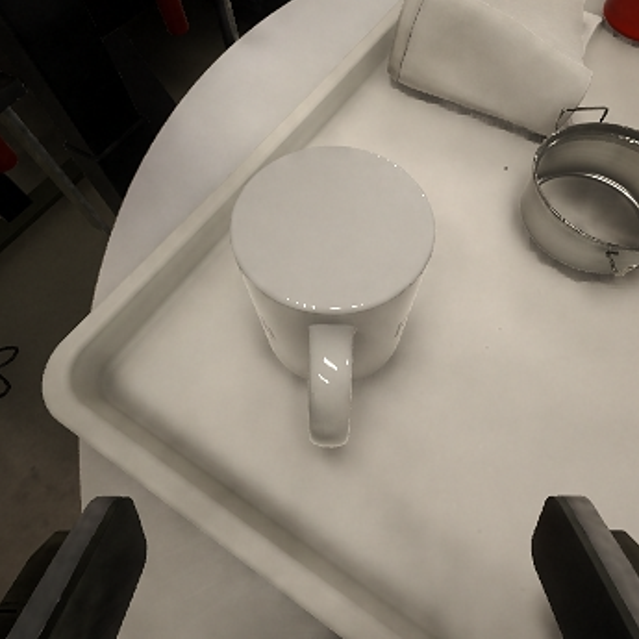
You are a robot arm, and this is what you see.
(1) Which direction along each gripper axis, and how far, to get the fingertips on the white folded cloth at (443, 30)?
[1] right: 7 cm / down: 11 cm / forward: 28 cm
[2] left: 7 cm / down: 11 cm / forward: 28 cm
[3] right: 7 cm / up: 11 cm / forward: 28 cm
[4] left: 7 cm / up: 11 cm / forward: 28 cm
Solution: 3
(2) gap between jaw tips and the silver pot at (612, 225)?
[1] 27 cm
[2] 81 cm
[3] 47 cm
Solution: 1
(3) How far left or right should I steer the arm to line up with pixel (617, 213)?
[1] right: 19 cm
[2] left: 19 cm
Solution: 1
